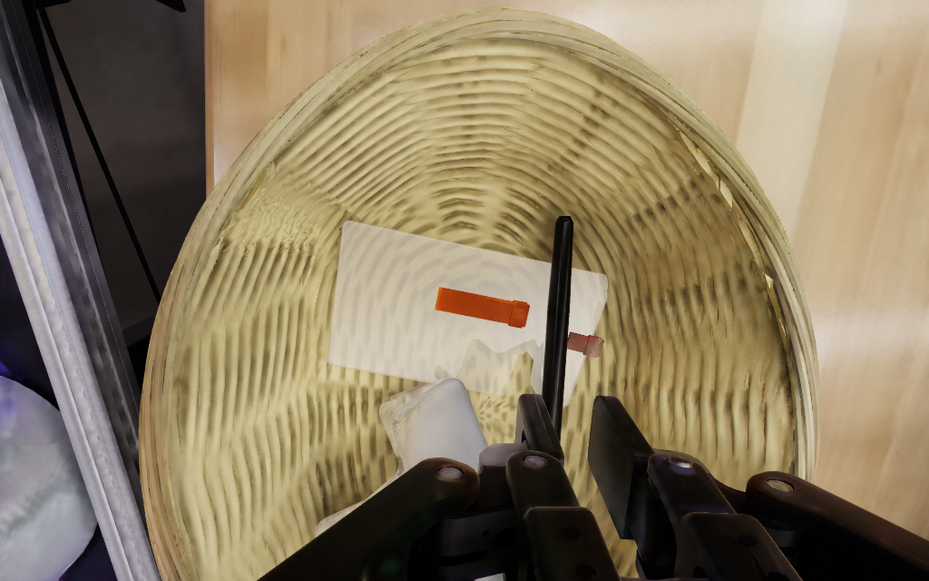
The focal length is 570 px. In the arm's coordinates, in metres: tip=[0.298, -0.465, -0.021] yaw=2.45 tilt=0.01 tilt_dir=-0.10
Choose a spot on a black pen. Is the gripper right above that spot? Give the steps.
Black pen: at (554, 390)
Spot straight below the gripper: (553, 398)
Gap right in the picture ≈ 0.000 m
Gap up in the picture ≈ 0.001 m
Picture right, in the arm's axes = (cos(yaw), sin(yaw)) = (cos(2.45), sin(2.45)) = (-0.770, 0.638)
Picture up, in the arm's axes = (-sin(yaw), cos(yaw)) = (-0.638, -0.770)
Move = gap right × picture right + gap up × picture up = 0.000 × (-0.770, 0.638) + 0.001 × (-0.638, -0.770) = (-0.001, -0.001) m
New position = tip + move = (0.298, -0.465) + (-0.001, -0.001) = (0.297, -0.466) m
Distance to move = √((-0.001)² + (-0.001)²) = 0.001 m
Lined up (within 0.02 m)? 0.001 < 0.02, so yes
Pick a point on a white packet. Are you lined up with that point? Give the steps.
White packet: at (387, 282)
Spot straight below the gripper: (553, 398)
Gap right in the picture ≈ -0.056 m
Gap up in the picture ≈ 0.034 m
Picture right, in the arm's axes = (cos(yaw), sin(yaw)) = (cos(2.45), sin(2.45)) = (-0.770, 0.638)
Picture up, in the arm's axes = (-sin(yaw), cos(yaw)) = (-0.638, -0.770)
Move = gap right × picture right + gap up × picture up = -0.056 × (-0.770, 0.638) + 0.034 × (-0.638, -0.770) = (0.021, -0.062) m
New position = tip + move = (0.298, -0.465) + (0.021, -0.062) = (0.319, -0.527) m
Distance to move = √(0.021² + (-0.062)²) = 0.065 m
Lined up (within 0.02 m)? 0.065 ≥ 0.02, so no
